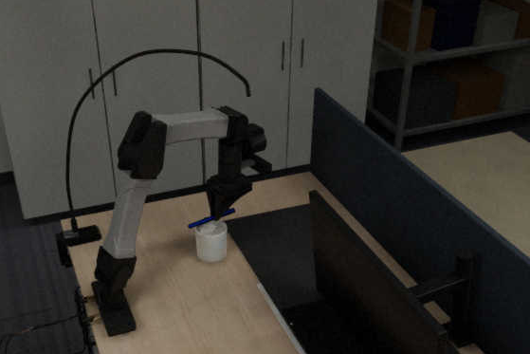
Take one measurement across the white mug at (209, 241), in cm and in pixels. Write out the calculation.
Actual size: about 7.8 cm
Edges: (196, 241), (226, 241)
Size in pixels = 226 - 196 = 30 px
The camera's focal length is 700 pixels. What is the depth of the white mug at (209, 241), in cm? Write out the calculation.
Distance = focal length * actual size / size in pixels = 700 * 7.8 / 30 = 182.0 cm
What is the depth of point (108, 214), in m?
2.03
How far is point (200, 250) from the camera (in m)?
1.81
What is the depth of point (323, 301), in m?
1.66
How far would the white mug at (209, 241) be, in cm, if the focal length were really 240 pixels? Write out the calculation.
Distance = focal length * actual size / size in pixels = 240 * 7.8 / 30 = 62.4 cm
